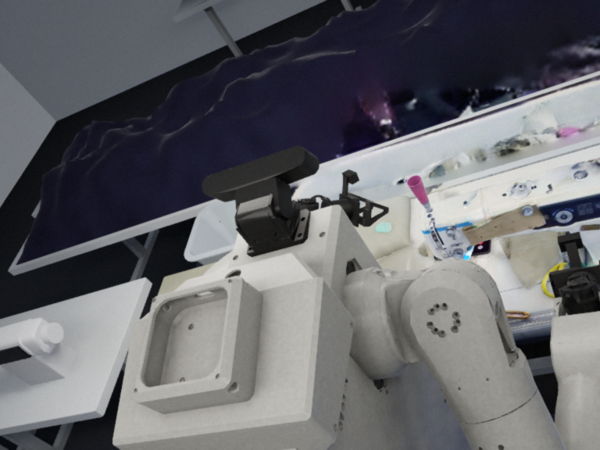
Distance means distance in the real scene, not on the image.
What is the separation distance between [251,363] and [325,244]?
0.807 feet

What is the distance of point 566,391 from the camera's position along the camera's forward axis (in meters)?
0.97

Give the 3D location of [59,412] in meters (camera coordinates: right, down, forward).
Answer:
(-0.805, 0.628, 2.111)

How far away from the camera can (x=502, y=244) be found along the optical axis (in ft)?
5.39

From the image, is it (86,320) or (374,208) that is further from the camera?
(86,320)

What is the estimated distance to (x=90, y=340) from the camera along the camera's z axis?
7.569 feet

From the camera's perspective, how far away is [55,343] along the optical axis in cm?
212.1

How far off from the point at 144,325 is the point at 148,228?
6.456ft

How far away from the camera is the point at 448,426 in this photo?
1096 millimetres

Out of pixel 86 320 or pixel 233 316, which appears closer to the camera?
pixel 233 316

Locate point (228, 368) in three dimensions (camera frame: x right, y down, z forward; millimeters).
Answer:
(-71, 143, 621)

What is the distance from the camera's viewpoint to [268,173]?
0.87 metres

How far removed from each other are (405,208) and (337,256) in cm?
108.8

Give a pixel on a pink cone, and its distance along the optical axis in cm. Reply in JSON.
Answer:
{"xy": [419, 191], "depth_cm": 146.9}

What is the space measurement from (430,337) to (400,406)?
0.594ft

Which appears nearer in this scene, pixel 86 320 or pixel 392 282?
pixel 392 282

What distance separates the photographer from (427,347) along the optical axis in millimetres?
790

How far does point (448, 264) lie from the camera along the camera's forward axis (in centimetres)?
82.0
